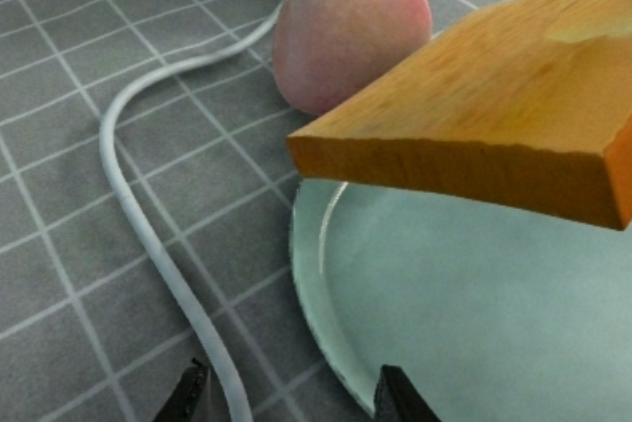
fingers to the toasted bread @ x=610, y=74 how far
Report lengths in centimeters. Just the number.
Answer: 10.4
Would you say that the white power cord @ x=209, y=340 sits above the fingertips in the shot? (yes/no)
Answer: yes
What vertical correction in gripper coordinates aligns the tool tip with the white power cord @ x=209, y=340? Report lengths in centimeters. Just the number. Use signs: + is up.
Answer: -2.0
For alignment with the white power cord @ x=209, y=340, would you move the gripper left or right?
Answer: left
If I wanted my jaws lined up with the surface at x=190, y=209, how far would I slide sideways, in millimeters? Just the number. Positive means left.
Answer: +45
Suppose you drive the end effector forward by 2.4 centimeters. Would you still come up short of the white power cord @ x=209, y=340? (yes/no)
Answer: yes
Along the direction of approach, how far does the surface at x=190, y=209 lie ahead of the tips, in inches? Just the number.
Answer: 4.5
